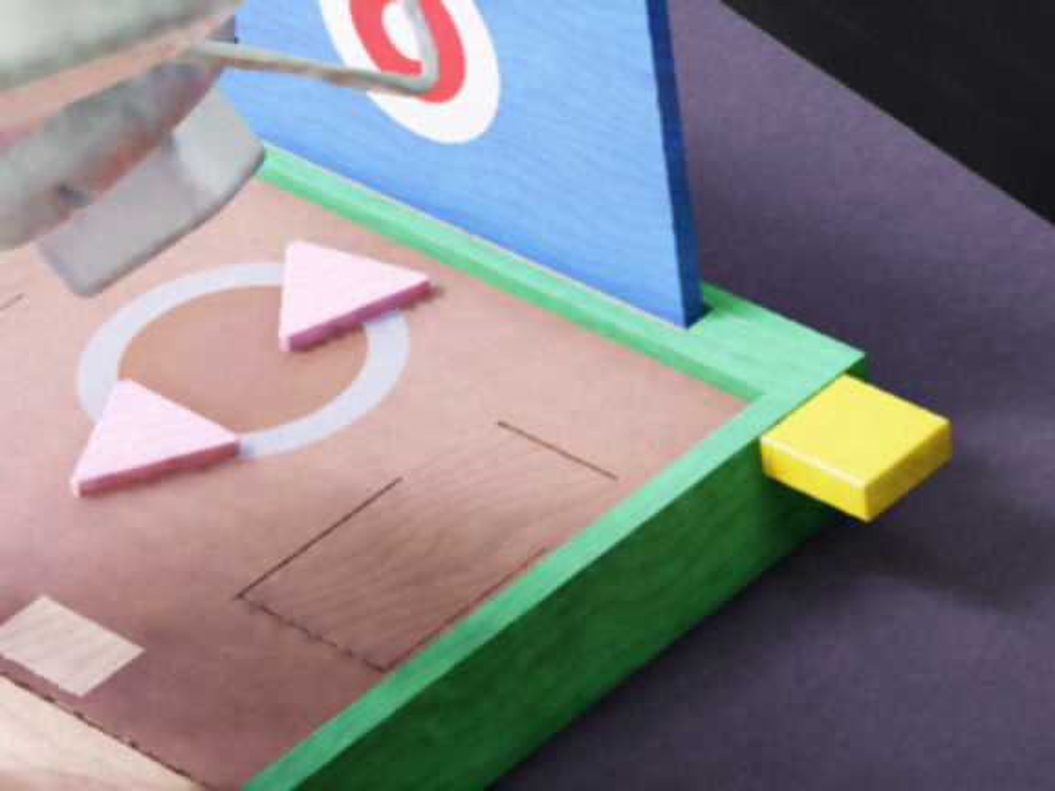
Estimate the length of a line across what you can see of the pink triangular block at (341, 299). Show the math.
Real span ≈ 3.0 cm
Endpoints: (282, 294), (401, 305)
Apparent span = √((401 - 282)² + (305 - 294)²) = 120 px
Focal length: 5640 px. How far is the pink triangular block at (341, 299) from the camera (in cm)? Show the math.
Depth = focal length · real span / apparent span = 5640 · 3.0 / 120 = 141.0 cm
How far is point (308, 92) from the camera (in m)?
1.428
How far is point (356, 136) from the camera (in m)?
1.423
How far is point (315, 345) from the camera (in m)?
1.384
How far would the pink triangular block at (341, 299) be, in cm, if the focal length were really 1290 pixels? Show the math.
Depth = focal length · real span / apparent span = 1290 · 3.0 / 120 = 32.2 cm
